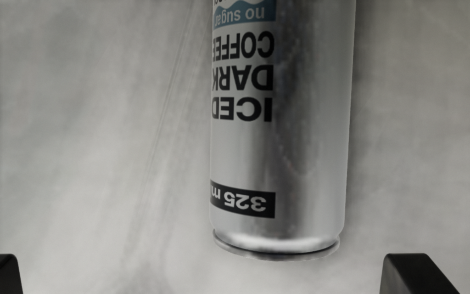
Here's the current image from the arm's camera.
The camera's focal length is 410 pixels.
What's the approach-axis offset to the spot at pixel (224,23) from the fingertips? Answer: 8.5 centimeters.
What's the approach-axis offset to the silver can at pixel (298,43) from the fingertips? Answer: 7.2 centimeters.
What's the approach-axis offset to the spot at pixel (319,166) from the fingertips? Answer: 6.6 centimeters.
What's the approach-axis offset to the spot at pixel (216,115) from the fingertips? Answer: 8.2 centimeters.
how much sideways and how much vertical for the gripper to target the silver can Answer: Right 2.8 centimeters; up 4.3 centimeters.
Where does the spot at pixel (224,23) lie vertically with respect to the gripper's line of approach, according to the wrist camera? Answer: Up 5.0 centimeters.
